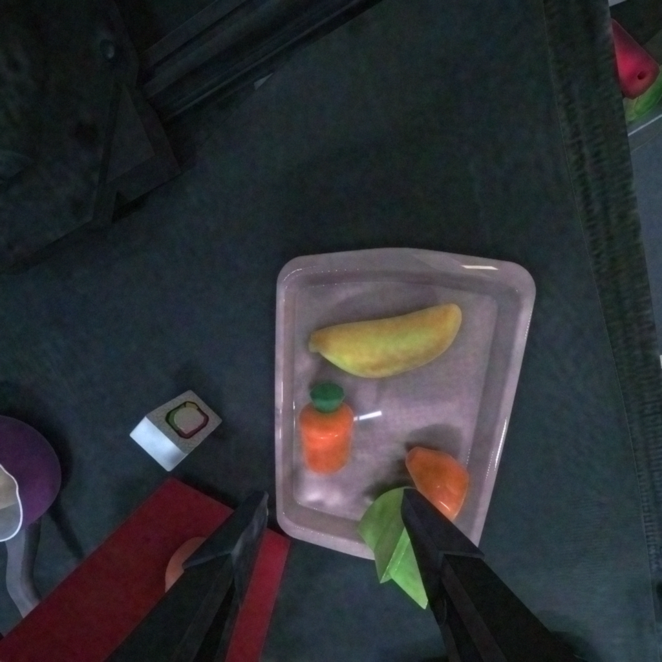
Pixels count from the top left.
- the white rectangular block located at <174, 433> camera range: 5.3 inches.
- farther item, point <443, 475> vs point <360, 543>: Point <360, 543>.
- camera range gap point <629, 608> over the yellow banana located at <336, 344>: 1.5 inches.
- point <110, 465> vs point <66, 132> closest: Point <66, 132>.
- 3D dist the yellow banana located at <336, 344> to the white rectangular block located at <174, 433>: 4.9 inches.
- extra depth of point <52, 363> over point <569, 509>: 1.4 inches.
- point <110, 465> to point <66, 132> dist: 10.1 inches.
